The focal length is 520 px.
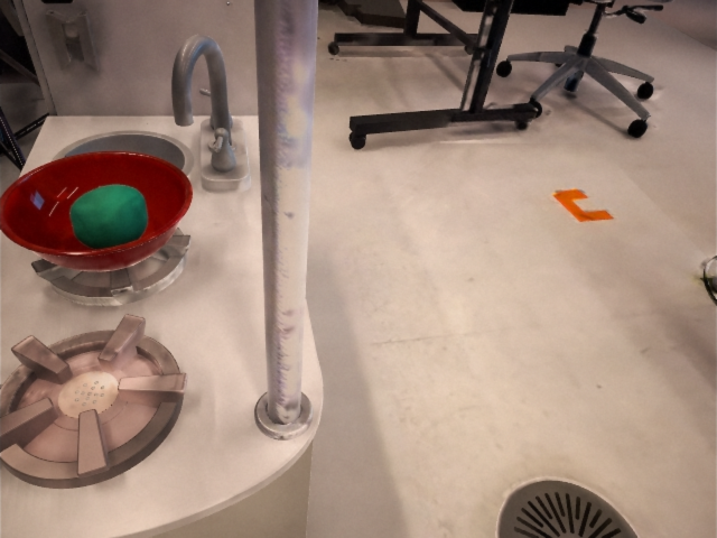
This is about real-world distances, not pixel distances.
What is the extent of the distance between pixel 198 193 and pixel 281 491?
347mm

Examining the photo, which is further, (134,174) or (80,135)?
(80,135)

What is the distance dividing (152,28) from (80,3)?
0.083m

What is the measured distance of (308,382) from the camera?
17.12 inches

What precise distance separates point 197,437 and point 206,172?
339 millimetres

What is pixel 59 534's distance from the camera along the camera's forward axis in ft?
1.086

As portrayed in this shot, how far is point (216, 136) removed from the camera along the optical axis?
595mm

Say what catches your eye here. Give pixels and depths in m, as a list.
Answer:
- faucet spout [201, 44]: 0.537 m
- office chair [569, 67]: 1.868 m
- green ball [89, 219]: 0.445 m
- tap handle [219, 156]: 0.608 m

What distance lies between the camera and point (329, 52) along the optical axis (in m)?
2.111

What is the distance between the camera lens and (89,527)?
0.336 m

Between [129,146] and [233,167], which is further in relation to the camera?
[129,146]

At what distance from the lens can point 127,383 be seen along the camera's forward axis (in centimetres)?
38.7

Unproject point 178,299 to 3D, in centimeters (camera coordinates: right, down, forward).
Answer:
(-16.8, 2.9, 48.9)

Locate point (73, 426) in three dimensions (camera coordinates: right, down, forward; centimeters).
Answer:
(-20.3, 11.2, 37.3)

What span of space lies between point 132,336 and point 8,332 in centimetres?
11.5

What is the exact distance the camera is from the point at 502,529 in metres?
0.791

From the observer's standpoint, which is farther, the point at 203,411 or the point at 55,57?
the point at 55,57

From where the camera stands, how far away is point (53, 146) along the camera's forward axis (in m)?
0.659
